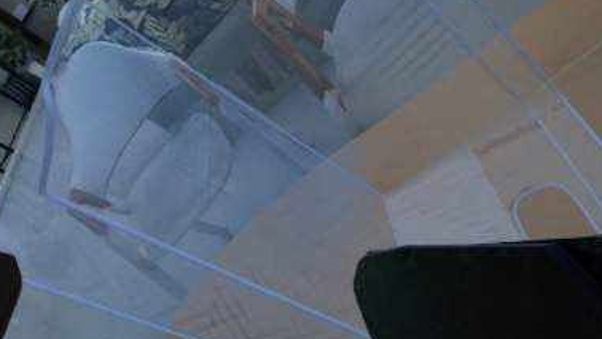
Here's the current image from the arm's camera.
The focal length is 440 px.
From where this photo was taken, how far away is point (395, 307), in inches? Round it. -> about 4 in
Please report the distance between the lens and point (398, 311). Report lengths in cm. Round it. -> about 10 cm
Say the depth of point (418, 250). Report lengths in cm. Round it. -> about 9 cm
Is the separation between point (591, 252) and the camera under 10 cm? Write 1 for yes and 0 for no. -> 1
